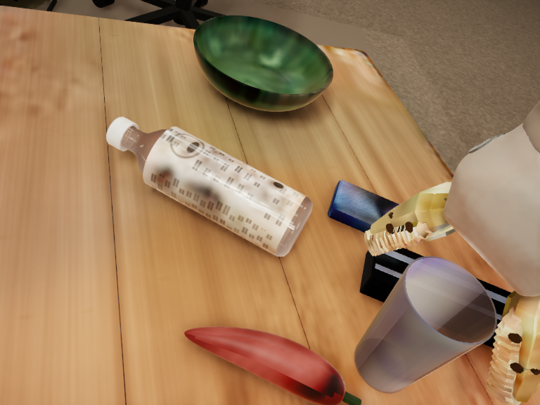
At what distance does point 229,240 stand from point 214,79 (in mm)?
219

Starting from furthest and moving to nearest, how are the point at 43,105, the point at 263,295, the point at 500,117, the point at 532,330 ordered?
the point at 500,117 → the point at 43,105 → the point at 263,295 → the point at 532,330

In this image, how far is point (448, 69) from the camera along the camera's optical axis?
202.0 cm

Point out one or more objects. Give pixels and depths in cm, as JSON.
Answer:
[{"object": "cup", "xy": [427, 316], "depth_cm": 38.8}, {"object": "dark green bowl", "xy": [244, 56], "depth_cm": 68.0}, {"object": "white bottle cap", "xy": [117, 129], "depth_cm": 45.5}]

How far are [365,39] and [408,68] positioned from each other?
0.776 ft

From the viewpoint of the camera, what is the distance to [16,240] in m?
0.39

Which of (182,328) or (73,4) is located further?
(73,4)

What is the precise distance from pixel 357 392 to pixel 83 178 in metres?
0.33

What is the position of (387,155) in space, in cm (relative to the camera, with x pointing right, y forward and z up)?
(16.1, 63.4, 6.5)

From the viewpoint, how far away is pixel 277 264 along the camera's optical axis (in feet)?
1.49

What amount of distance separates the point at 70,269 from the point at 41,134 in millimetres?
175

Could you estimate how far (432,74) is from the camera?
6.363 feet

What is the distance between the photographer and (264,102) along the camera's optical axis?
56.4cm

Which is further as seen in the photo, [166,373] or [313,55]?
[313,55]

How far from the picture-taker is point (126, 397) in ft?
1.09

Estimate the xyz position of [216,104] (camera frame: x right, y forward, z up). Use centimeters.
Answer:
(-7.1, 60.6, 12.9)

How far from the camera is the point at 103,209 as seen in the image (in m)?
0.44

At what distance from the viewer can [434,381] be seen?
1.353ft
